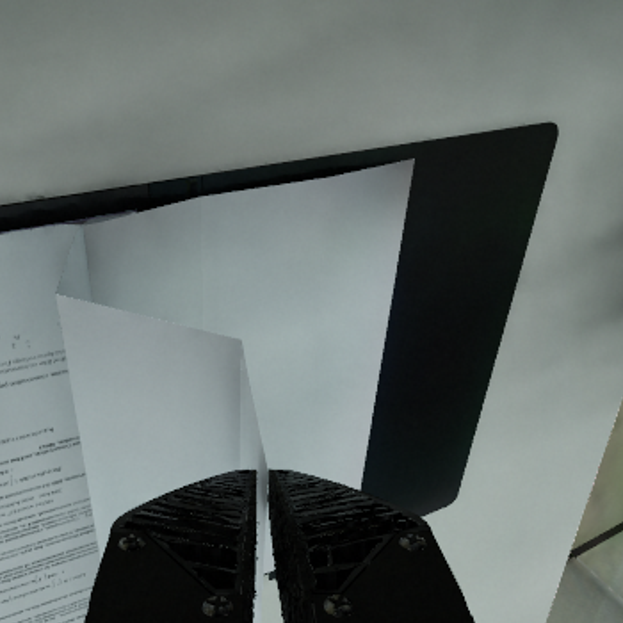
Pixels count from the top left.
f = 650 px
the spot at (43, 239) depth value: 264 millimeters.
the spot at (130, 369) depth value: 223 millimeters.
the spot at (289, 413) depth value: 401 millimeters.
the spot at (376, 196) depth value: 360 millimeters.
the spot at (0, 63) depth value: 239 millimeters.
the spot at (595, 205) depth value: 477 millimeters.
